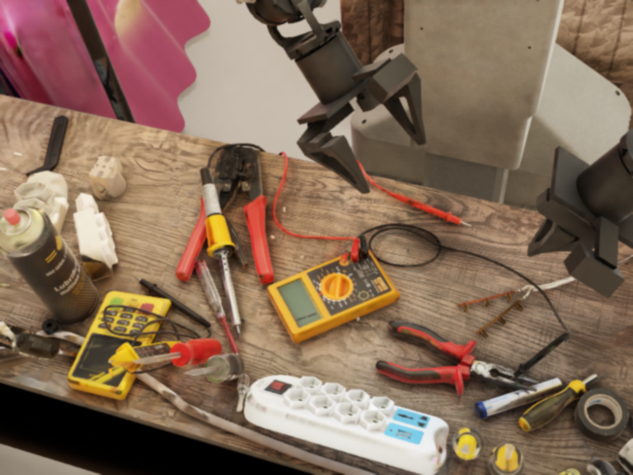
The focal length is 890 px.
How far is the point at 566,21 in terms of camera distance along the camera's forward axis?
161.9 centimetres

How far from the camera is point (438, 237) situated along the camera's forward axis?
103.2 cm

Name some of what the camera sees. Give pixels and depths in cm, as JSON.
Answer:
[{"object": "red screwdriver", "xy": [193, 355], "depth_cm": 89.4}, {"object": "white power strip", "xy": [422, 442], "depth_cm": 82.5}, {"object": "spray can", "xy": [22, 246], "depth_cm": 87.2}, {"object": "red pliers", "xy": [483, 370], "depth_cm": 91.8}, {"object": "red multimeter probe", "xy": [452, 218], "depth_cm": 103.6}, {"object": "yellow multimeter", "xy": [333, 306], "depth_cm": 96.6}]

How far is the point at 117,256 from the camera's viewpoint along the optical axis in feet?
3.443

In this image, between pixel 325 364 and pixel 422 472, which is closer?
pixel 422 472

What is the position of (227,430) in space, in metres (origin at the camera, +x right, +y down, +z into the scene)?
(-0.091, 0.198, 0.917)

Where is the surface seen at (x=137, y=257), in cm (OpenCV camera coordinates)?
(-21.1, 2.4, 104.7)

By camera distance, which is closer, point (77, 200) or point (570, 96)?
point (77, 200)

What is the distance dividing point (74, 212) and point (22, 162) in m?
0.113

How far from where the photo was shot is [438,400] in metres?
0.925

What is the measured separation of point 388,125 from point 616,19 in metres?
0.455

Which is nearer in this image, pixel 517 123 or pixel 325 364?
pixel 325 364

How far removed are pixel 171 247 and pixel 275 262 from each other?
0.127 meters

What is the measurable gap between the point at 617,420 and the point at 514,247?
0.751 feet

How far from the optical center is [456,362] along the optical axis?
93.5 cm

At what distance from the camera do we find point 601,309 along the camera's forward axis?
38.11 inches

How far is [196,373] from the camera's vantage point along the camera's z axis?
80.1 centimetres

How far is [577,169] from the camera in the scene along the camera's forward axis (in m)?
0.820
